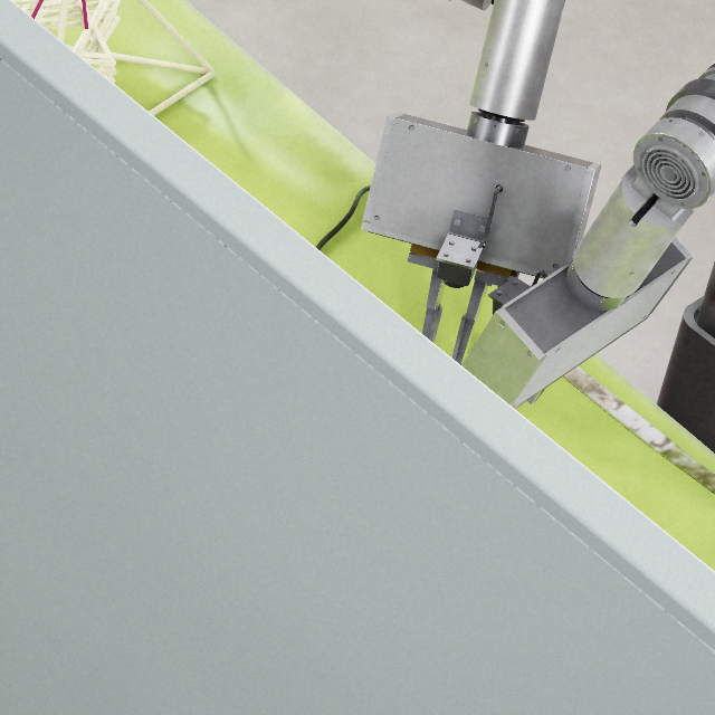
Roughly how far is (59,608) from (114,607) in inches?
2.17

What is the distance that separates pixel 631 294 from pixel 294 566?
0.632m

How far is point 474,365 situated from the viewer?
5.837 ft

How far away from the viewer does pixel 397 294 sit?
2019 millimetres

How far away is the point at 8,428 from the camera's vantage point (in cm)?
133.0

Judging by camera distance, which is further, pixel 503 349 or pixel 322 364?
pixel 503 349

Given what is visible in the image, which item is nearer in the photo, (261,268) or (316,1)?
(261,268)

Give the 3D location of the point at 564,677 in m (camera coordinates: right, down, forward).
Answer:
(0.083, 0.128, 1.072)

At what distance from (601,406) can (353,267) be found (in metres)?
0.222

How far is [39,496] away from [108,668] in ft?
0.320

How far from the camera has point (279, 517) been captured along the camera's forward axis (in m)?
1.178

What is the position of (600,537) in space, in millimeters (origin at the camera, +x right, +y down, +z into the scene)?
(92, 68, 1017)

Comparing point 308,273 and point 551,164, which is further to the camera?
point 551,164

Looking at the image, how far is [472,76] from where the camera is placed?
3.508 meters

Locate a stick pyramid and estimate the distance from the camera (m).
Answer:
[95, 54], 2.056 m

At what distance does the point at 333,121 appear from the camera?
3.406m

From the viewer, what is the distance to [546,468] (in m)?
1.036

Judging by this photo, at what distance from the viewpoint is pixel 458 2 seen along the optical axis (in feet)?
11.870
